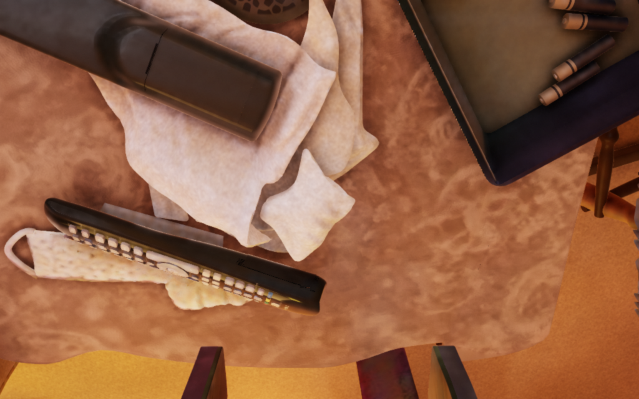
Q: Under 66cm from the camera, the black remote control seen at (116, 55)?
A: yes
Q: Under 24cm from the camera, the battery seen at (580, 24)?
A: no
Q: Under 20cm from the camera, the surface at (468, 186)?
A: no
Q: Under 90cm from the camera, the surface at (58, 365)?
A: no
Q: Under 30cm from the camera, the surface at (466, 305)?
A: no
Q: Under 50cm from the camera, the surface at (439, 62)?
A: yes
